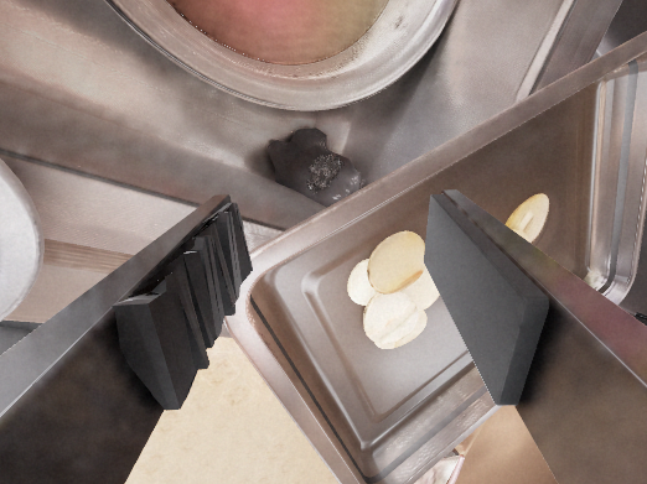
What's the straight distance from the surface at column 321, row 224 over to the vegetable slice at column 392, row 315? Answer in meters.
0.105 meters
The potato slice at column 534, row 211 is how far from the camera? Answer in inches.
10.6 inches
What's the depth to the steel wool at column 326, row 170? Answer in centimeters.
38.8 centimeters
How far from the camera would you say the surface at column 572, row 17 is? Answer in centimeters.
23.2 centimeters
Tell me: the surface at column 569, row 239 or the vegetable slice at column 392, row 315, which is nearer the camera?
the vegetable slice at column 392, row 315
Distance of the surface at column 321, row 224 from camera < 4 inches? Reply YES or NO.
NO
